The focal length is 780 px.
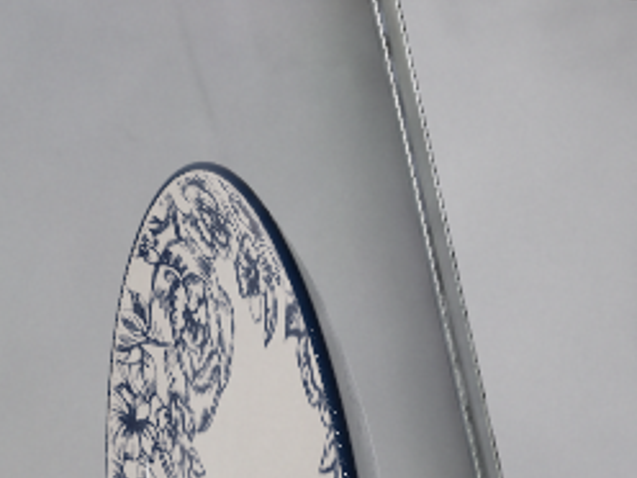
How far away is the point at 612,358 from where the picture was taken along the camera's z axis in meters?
0.534

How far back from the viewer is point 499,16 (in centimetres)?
56.0

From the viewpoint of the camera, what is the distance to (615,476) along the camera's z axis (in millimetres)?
554

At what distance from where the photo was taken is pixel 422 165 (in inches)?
27.08

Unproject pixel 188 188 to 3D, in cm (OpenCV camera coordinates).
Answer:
(-3.8, -1.4, 23.0)

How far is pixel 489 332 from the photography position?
0.644 meters

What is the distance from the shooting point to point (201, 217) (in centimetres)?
23.6

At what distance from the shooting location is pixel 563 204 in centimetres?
54.4

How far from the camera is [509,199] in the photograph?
1.934ft

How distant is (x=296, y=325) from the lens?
188mm
